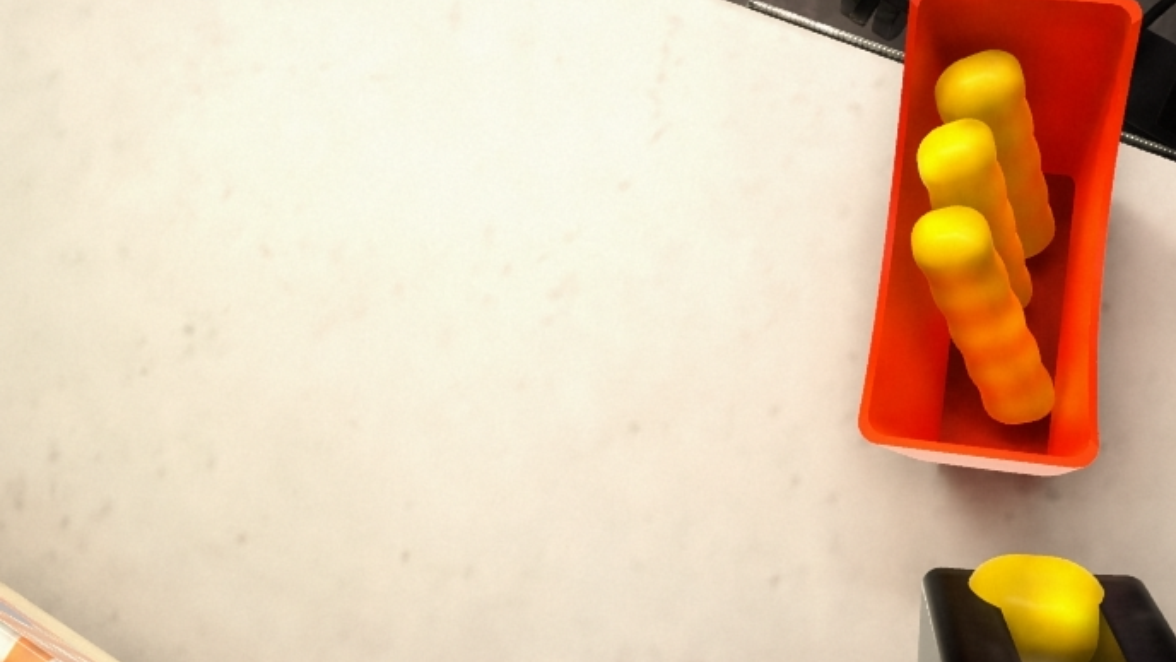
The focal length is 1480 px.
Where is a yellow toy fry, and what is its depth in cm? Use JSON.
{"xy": [944, 247], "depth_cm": 24.3}
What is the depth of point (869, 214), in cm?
30.0
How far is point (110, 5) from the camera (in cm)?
33.9
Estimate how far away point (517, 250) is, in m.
0.31
